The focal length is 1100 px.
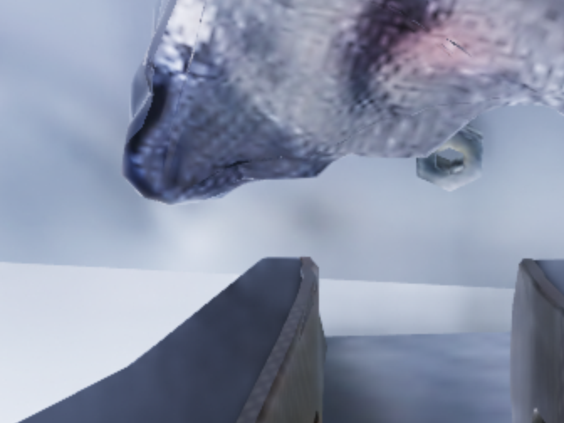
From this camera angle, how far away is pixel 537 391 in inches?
3.22

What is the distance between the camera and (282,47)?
0.345 ft

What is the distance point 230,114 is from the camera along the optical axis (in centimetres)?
11.0

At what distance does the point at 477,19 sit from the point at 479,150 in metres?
0.038

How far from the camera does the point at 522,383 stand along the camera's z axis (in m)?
0.090

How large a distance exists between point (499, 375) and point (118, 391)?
10.4cm

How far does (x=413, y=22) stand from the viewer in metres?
0.102

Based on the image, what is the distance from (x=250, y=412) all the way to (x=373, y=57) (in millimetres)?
58

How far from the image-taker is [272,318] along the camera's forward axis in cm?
7.3

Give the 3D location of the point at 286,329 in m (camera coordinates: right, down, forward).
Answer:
(0.000, 0.007, 0.069)

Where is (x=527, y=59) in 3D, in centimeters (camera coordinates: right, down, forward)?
(2.4, -1.5, 10.4)

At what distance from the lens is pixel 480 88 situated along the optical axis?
0.354 feet

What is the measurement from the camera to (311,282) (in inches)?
3.27

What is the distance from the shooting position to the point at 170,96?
109 mm

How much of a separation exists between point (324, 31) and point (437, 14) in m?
0.011

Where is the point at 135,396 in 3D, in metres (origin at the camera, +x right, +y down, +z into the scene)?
(-0.007, 0.009, 0.057)
